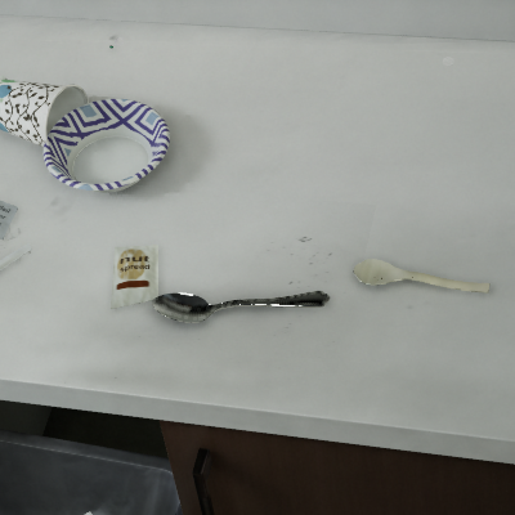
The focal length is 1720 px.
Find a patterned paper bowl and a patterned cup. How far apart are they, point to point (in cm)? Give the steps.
Patterned paper bowl: at (121, 144), depth ≈ 209.7 cm
Patterned cup: at (28, 119), depth ≈ 206.9 cm
Offset in the image plane ≈ 11.5 cm
Depth offset = 209.7 - 206.9 = 2.8 cm
Straight-line distance = √(offset in the image plane² + depth offset²) = √(11.5² + 2.8²) = 11.8 cm
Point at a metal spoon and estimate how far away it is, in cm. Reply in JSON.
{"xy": [170, 305], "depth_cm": 190.0}
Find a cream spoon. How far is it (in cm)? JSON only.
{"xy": [372, 272], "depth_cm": 189.4}
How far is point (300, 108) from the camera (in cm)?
208.6
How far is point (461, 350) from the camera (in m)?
1.806
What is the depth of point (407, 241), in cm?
191.8
